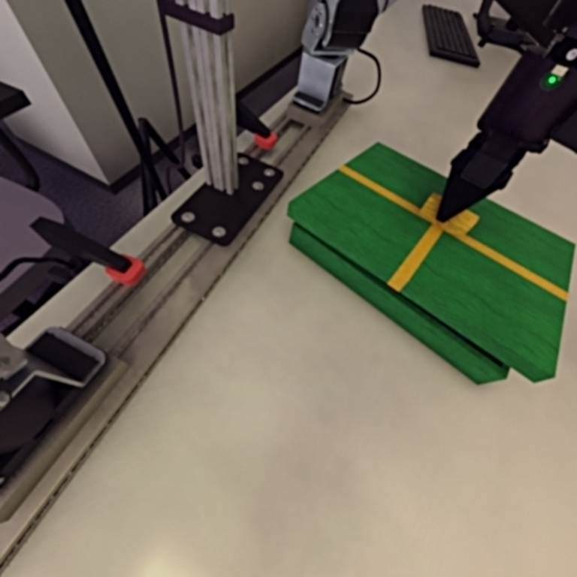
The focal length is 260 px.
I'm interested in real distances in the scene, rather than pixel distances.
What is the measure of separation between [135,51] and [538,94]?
147.5 centimetres

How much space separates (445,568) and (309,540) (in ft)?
0.386

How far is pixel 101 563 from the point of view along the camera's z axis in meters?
0.194

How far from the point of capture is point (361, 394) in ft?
0.911

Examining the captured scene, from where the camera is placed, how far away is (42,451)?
18.8 centimetres

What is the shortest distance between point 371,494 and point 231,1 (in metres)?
2.128

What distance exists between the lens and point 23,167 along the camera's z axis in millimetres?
687

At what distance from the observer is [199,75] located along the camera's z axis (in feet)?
0.814

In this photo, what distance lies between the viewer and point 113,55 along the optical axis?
101.7cm

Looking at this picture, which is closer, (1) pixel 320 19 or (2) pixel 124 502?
(2) pixel 124 502

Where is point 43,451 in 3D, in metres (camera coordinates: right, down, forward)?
(-0.177, 0.118, 0.188)

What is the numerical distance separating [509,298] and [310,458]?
0.830ft

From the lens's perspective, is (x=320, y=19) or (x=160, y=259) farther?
(x=320, y=19)

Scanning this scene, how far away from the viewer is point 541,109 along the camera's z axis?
0.635 feet

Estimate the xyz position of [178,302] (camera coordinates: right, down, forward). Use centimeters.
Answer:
(-11.7, 1.5, 27.8)

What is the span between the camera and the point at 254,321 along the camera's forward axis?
30.1 cm

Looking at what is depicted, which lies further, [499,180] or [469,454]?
[469,454]
